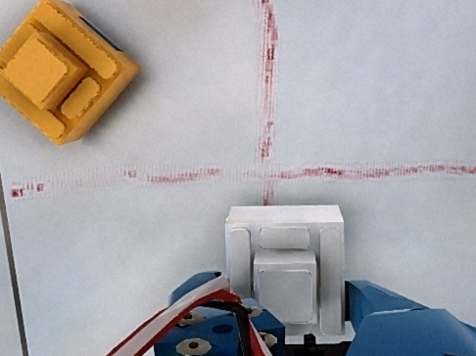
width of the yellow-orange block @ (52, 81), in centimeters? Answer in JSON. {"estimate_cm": 3.5}
